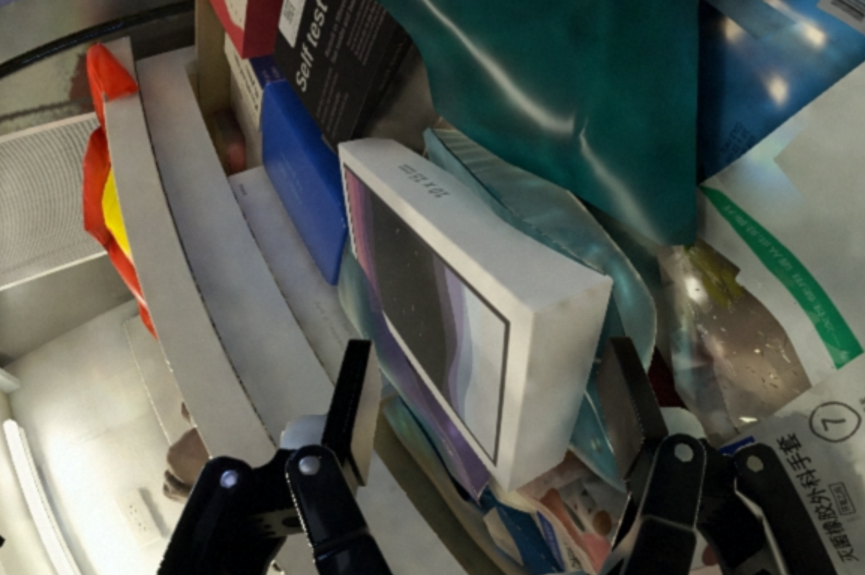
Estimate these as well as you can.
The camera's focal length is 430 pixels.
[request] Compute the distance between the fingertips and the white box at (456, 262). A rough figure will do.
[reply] 0.03 meters
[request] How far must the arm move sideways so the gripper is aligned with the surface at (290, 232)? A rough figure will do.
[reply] left 0.16 meters
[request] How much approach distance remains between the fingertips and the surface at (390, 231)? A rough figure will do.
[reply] 0.07 meters
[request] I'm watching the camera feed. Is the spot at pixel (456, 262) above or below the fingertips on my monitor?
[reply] above
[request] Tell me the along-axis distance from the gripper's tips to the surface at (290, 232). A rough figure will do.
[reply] 0.22 meters
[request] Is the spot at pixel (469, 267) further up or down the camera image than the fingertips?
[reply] up
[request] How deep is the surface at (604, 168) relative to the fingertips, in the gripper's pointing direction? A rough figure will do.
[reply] 0.02 meters
